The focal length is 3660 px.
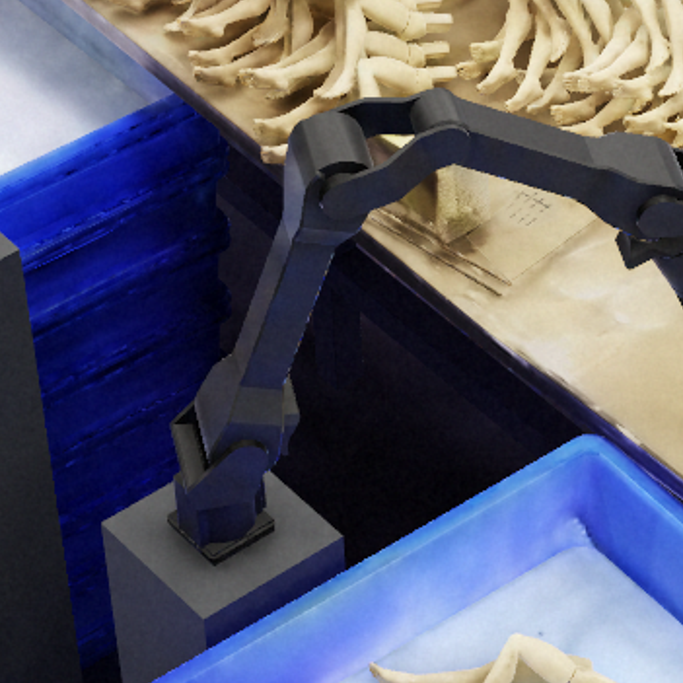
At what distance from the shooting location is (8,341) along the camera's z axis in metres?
3.269

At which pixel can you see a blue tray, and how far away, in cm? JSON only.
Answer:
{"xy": [611, 522], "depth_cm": 301.5}

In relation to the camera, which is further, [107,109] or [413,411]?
[413,411]

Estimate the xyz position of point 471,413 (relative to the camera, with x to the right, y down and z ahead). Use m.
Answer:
(0.149, 0.082, 4.183)

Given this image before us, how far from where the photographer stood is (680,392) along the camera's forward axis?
9.976ft

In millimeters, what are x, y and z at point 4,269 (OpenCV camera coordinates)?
(-295, -63, 3216)

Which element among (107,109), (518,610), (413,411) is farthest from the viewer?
(413,411)

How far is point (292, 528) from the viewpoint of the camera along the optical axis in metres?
2.949

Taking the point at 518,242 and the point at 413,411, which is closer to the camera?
the point at 518,242

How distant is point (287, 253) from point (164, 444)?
1.094m

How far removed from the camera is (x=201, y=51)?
3.402 meters

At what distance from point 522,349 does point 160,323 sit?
0.696 metres

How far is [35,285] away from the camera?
355.5 cm

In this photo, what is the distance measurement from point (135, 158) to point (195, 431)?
688 millimetres

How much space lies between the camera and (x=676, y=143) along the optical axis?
323.8 centimetres

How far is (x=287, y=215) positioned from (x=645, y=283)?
0.496m

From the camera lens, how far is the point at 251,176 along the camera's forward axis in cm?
419.7

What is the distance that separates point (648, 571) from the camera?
2.997m
